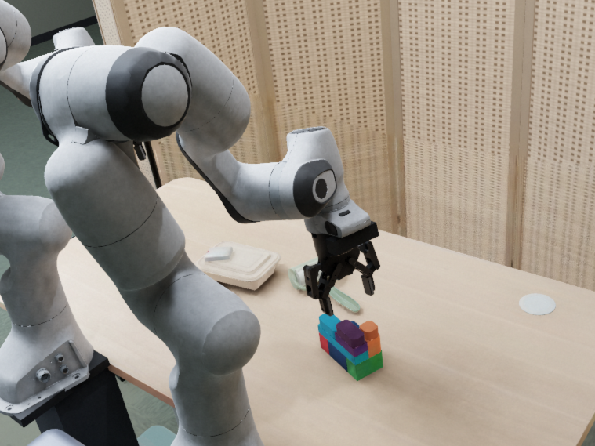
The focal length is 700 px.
How far into the scene is the spot at pixel <546, 374>, counting from the camera in centimeters?
=> about 127 cm
Which of these two is further from the camera: the colourful toy block tower at <345, 345>, the spot at pixel <403, 43>?
=> the spot at pixel <403, 43>
distance camera the spot at pixel <0, 381>
I need it in centimeters.
=> about 134 cm
How far from the camera would you say the spot at pixel <172, 405> is in centimeters?
=> about 135 cm
Which one is deeper in the image, the spot at pixel <10, 377> or the spot at pixel <563, 246>?
=> the spot at pixel <563, 246>
Find the depth of the spot at pixel <575, 144>. I need it in centimeters.
=> about 208 cm
